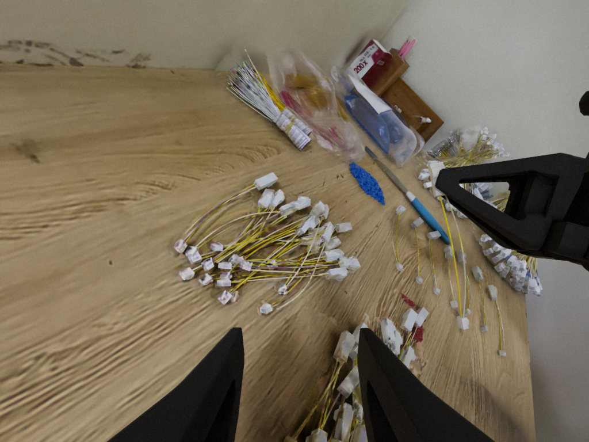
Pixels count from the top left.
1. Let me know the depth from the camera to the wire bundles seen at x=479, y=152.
27.4 inches or so.
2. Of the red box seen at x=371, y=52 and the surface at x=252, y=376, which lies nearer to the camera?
the surface at x=252, y=376
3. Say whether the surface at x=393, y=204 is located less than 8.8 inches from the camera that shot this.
No
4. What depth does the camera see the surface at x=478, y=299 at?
19.8 inches or so.
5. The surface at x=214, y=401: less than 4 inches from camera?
Yes
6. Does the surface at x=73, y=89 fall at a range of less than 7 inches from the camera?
No
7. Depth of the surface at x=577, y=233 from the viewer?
7.9 inches.
